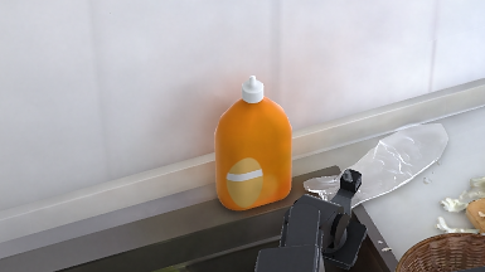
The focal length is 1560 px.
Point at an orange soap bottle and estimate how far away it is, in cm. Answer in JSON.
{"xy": [238, 142], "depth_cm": 256.4}
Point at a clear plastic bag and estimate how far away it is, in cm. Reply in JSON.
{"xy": [407, 151], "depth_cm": 275.5}
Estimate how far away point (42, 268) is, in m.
2.61
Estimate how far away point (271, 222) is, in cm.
269.7
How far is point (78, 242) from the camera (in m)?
2.65
